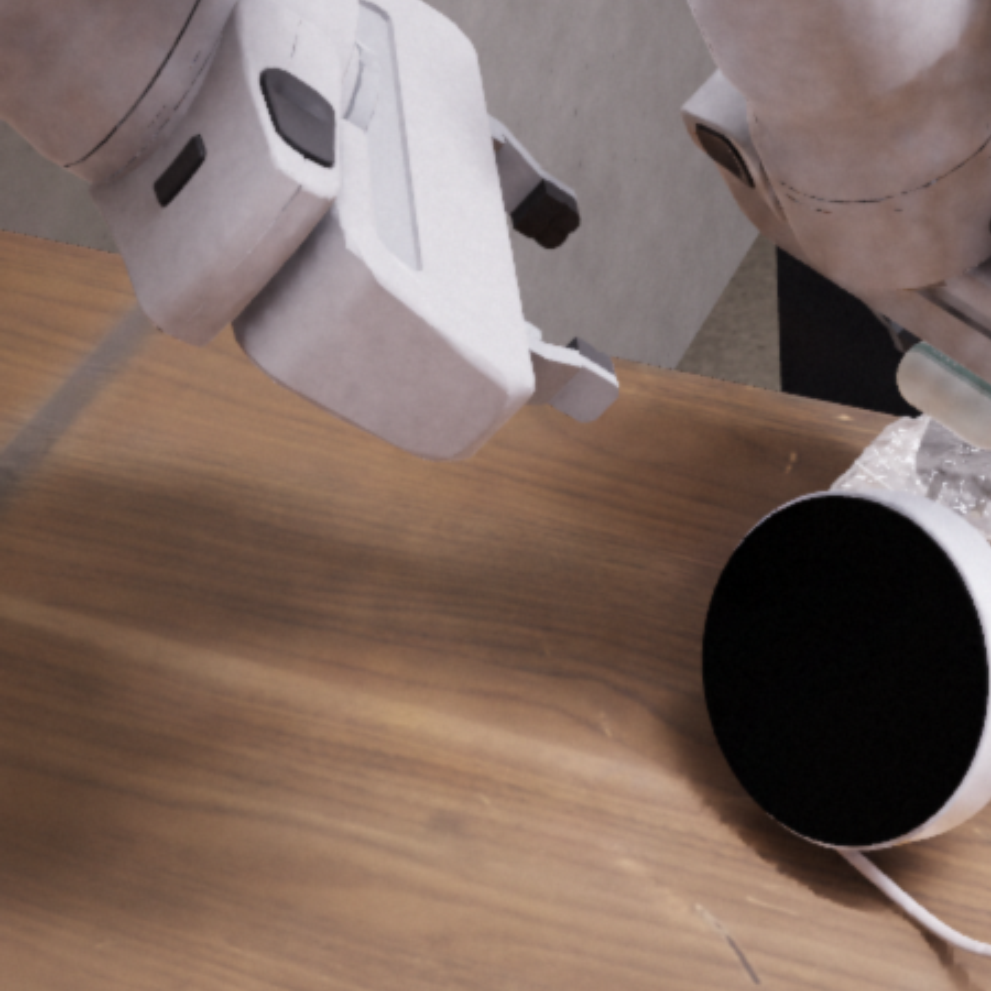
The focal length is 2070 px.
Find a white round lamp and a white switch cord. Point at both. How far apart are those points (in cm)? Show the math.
White round lamp: at (815, 710), depth ≈ 69.4 cm
White switch cord: at (943, 934), depth ≈ 67.9 cm
Difference across the image ≈ 8.3 cm
Depth difference = 69.4 - 67.9 = 1.5 cm
Straight-line distance = √(difference across the image² + depth difference²) = √(8.3² + 1.5²) = 8.4 cm
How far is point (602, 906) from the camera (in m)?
0.704
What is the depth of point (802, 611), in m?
0.697
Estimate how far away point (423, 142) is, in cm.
62.6
